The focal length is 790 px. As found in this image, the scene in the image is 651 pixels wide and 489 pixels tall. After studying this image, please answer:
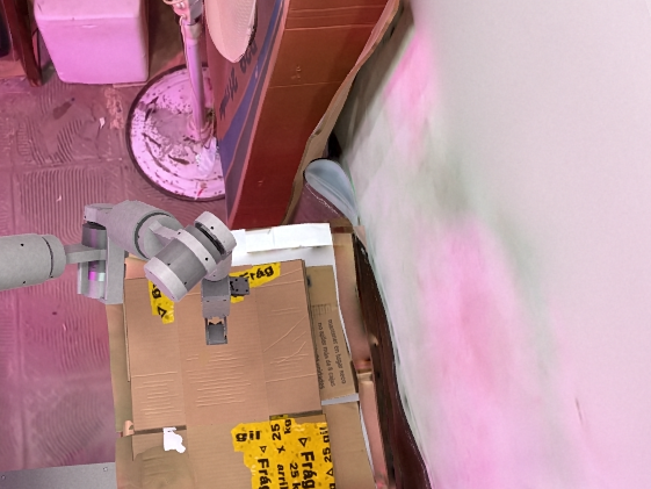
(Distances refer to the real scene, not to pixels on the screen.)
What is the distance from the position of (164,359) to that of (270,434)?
248 millimetres

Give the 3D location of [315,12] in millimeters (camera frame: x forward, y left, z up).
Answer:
(1419, 20, 411)

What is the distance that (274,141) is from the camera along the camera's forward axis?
1.86 metres

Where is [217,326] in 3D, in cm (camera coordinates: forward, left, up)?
(119.4, 16.5, -12.6)

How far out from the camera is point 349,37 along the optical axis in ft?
4.99

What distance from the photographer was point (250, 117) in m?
1.90

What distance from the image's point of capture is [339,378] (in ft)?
4.94

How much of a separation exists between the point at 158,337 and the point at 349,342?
14.84 inches

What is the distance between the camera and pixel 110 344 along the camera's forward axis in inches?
59.12

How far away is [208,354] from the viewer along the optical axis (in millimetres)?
1489

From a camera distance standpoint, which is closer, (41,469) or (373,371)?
(373,371)

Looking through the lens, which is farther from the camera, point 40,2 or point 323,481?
point 40,2

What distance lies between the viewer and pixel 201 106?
7.727ft

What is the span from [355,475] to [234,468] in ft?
0.73

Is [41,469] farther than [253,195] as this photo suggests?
No

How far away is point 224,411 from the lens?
4.785 ft

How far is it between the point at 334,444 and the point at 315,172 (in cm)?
68.1
